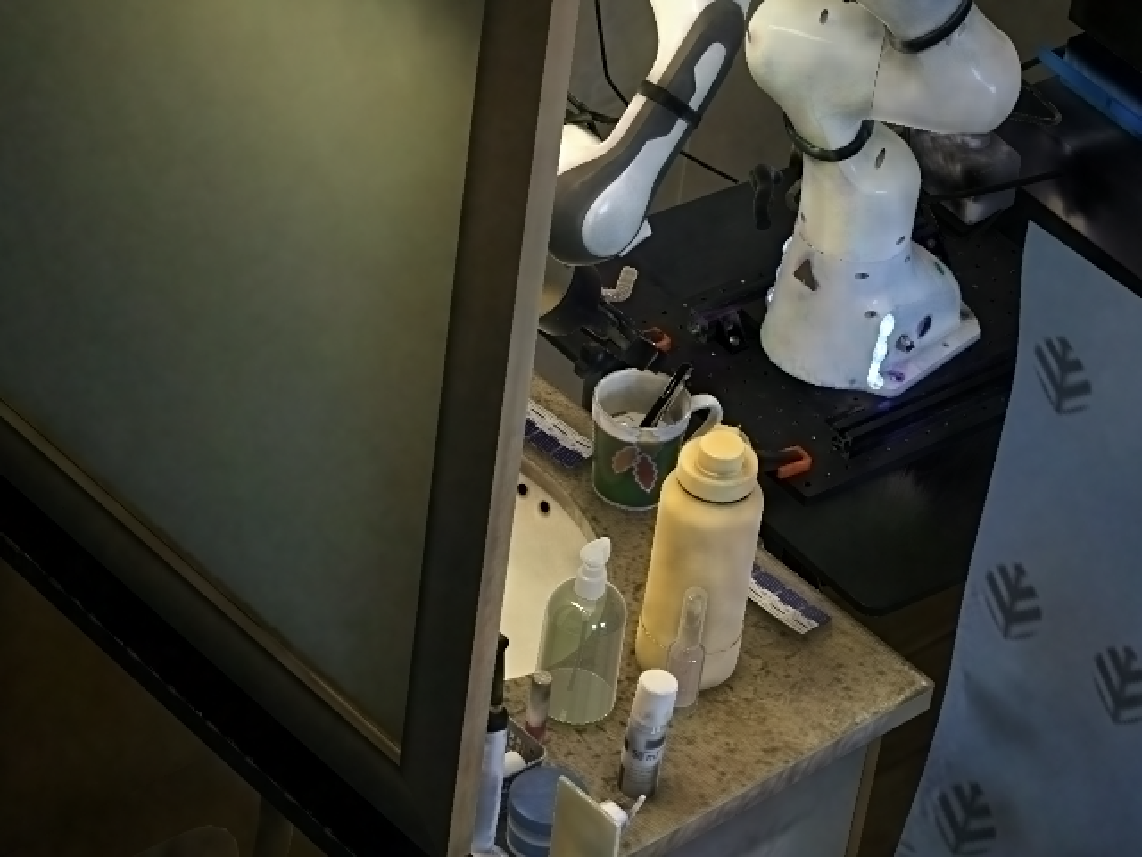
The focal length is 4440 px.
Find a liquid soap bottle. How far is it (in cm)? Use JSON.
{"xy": [577, 695], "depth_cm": 390.0}
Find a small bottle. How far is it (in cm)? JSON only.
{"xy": [630, 779], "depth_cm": 385.3}
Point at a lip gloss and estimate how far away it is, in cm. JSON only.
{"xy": [536, 702], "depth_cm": 381.2}
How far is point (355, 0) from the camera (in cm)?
333.4
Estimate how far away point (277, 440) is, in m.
3.642
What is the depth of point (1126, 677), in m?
2.974
